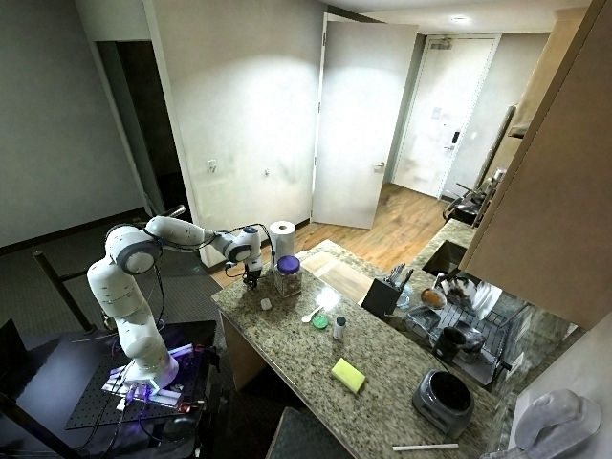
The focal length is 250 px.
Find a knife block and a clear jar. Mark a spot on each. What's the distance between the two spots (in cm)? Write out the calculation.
Knife block: pixel (383, 292), depth ≈ 125.5 cm
Clear jar: pixel (287, 289), depth ≈ 125.3 cm
Offset across the image ≈ 48.4 cm
Depth offset = 125.5 - 125.3 = 0.2 cm
Distance = √(offset across the image² + depth offset²) = √(48.4² + 0.2²) = 48.4 cm
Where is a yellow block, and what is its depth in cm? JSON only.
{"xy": [350, 375], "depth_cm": 95.4}
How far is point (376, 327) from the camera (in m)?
1.163
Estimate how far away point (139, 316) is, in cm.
89.9
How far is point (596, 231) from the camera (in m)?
0.571
